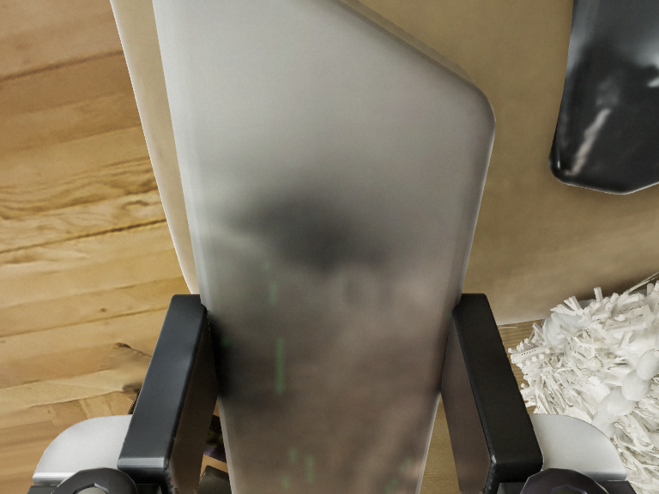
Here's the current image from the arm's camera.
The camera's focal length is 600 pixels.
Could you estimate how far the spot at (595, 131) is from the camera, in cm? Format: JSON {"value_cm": 16.1}
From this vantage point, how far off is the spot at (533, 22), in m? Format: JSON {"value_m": 0.150}
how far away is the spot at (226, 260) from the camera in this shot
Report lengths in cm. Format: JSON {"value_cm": 10.0}
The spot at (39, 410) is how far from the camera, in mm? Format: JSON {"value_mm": 1137}
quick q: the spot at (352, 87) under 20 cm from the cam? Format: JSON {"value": true}
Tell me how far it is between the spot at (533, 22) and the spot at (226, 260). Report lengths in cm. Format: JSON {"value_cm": 10.3}
